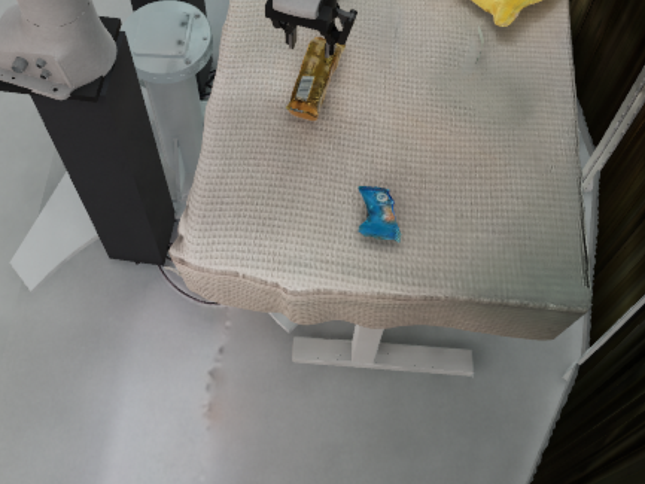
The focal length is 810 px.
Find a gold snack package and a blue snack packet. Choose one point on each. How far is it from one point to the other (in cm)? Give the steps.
Gold snack package: pixel (313, 88), depth ≈ 129.1 cm
Blue snack packet: pixel (377, 207), depth ≈ 119.2 cm
Offset in the image plane ≈ 20.4 cm
Depth offset = 129.1 − 119.2 = 9.9 cm
Distance = √(offset in the image plane² + depth offset²) = √(20.4² + 9.9²) = 22.7 cm
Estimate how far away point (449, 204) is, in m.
1.235
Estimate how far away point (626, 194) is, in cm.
170.7
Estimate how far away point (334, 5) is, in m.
1.177
